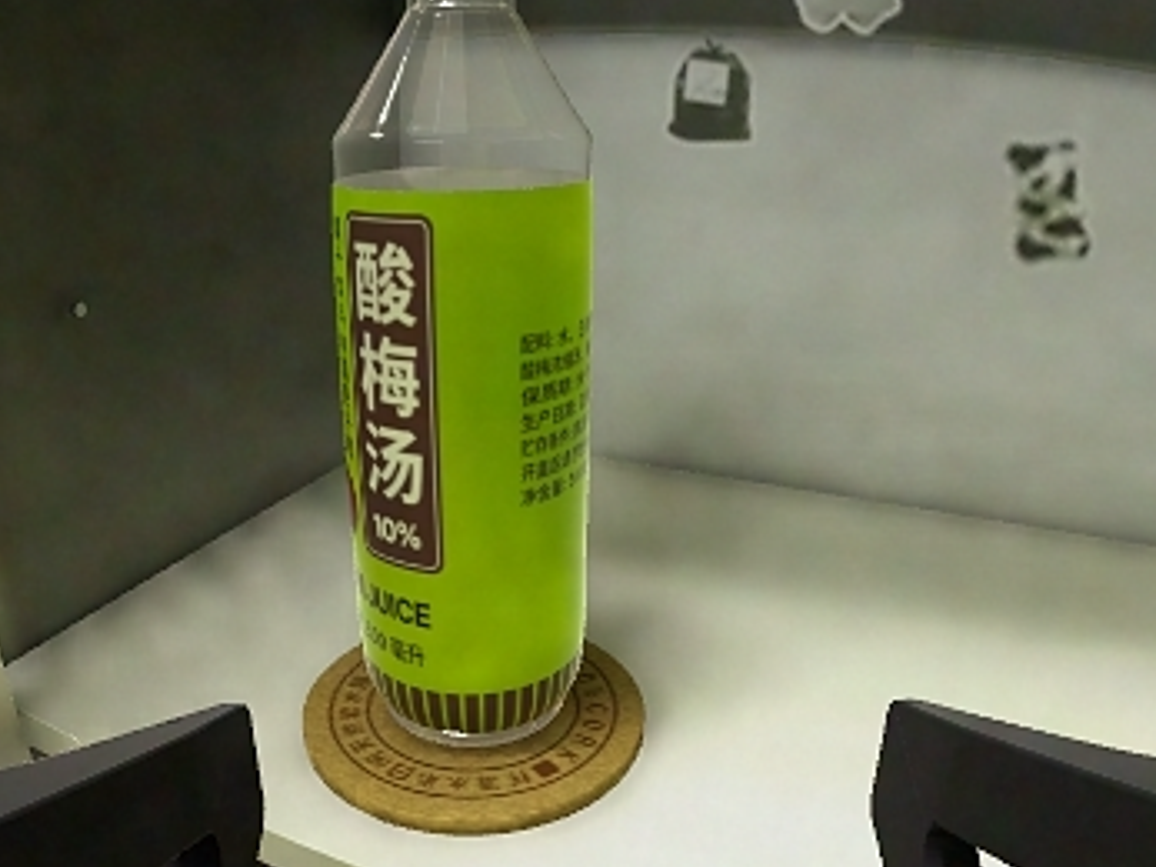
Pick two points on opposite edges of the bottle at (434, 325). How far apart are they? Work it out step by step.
True size ≈ 6.0 cm
Edge pixels: (337, 325), (592, 325)
Apparent size = 592 - 337 = 255 px
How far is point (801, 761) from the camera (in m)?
0.255
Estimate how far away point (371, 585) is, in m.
0.241
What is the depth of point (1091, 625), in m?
0.316
